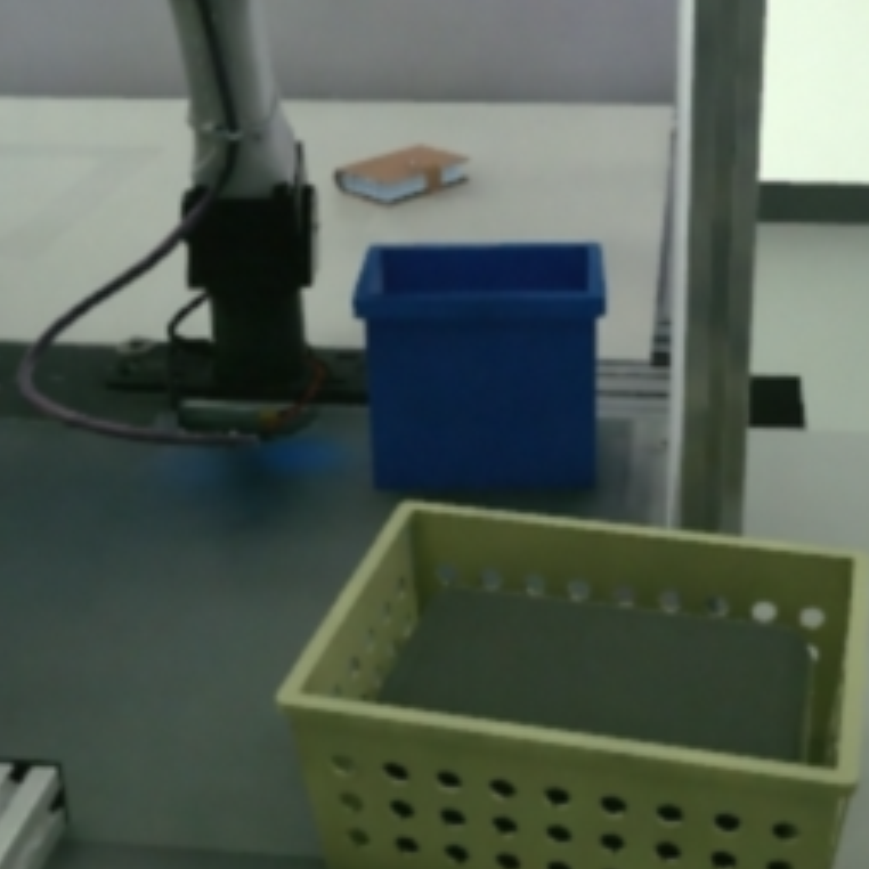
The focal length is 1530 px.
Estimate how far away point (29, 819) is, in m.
0.59
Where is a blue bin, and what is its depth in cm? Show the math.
Position in the image: (528, 340)
Opposite edges: (478, 243), (478, 489)
Size in pixels = 489 - 243 = 246 px
Actual size ≈ 14.6 cm
Depth = focal length × actual size / size in pixels = 1530 × 14.6 / 246 = 90.8 cm
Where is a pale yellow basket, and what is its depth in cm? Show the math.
Position in the image: (727, 764)
Opposite edges: (281, 687), (858, 751)
Size in pixels = √((858 - 281)² + (751 - 687)²) = 581 px
Actual size ≈ 20.7 cm
Depth = focal length × actual size / size in pixels = 1530 × 20.7 / 581 = 54.5 cm
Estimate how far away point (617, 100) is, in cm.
177.3
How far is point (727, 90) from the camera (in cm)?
65.6
